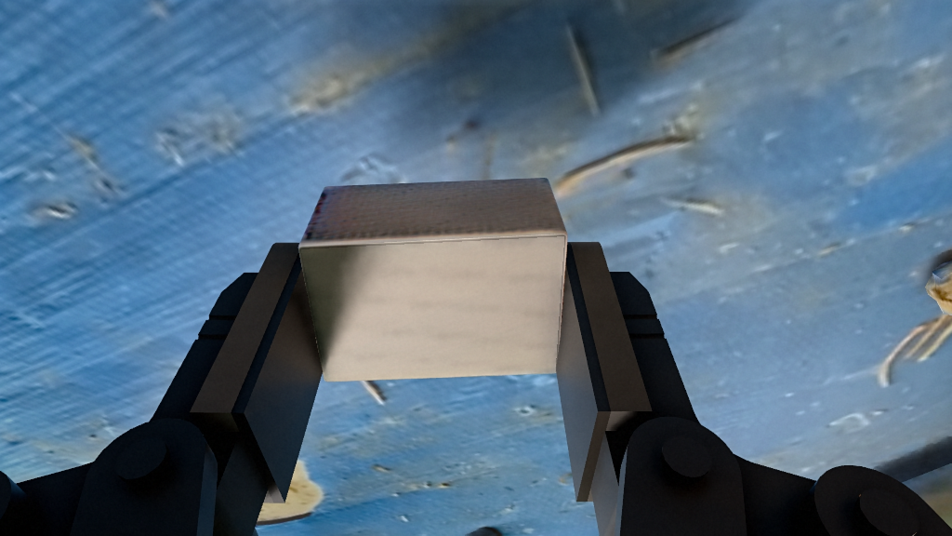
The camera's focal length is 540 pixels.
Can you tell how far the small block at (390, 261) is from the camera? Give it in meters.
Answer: 0.083m.
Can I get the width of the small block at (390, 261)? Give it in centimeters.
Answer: 4.1cm.
